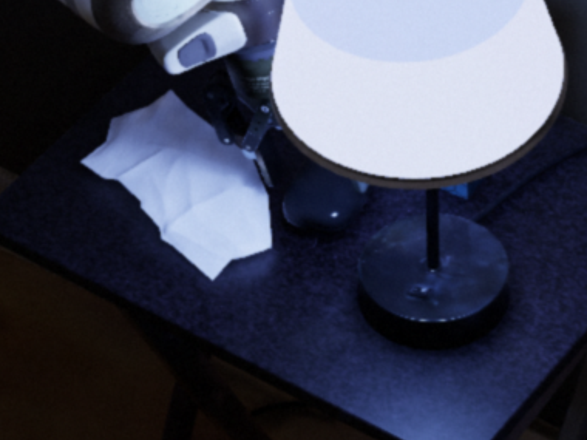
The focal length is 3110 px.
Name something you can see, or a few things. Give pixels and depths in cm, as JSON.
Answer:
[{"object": "table lamp", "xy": [454, 96], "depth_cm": 216.3}]

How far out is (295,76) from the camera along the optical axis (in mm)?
2212

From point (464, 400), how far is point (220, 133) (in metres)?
0.303

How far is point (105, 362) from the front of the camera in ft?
10.827

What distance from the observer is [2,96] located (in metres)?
3.268

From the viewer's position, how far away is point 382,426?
2.356 m

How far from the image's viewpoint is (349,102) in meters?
2.178

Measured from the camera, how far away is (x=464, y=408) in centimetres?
236.5

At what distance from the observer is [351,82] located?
2168mm

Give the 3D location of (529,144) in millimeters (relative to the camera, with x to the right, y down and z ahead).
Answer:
(168, -54, 2213)

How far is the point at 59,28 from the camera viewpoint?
3.130 meters

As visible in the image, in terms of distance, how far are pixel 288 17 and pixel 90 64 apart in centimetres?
94.9

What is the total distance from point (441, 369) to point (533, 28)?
1.071ft

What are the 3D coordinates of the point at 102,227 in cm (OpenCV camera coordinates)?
(-15.4, 0.6, 251.5)

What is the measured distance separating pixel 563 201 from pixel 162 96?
351 millimetres

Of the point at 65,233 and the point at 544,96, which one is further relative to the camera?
the point at 65,233

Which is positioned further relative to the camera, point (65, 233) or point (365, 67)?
point (65, 233)
